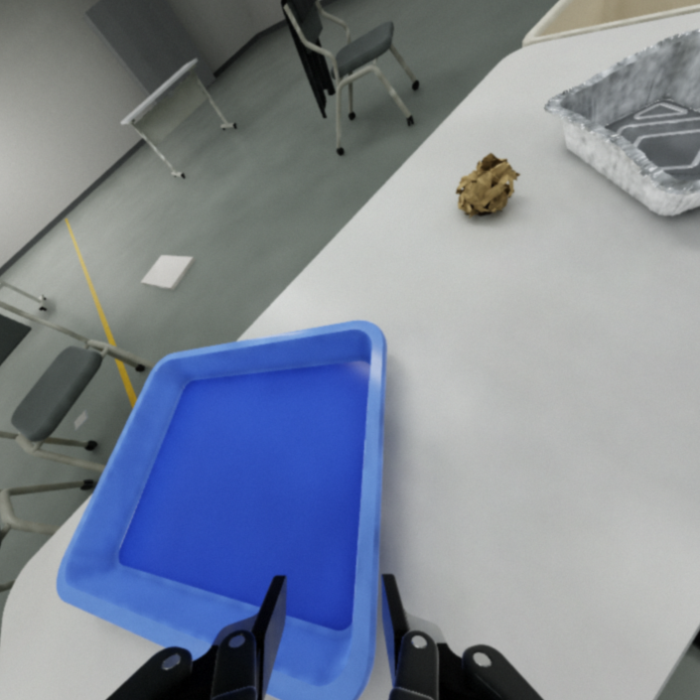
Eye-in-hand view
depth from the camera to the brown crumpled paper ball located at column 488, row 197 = 0.337 m
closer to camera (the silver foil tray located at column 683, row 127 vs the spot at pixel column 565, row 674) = the spot at pixel column 565, row 674
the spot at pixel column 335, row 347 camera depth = 0.325 m
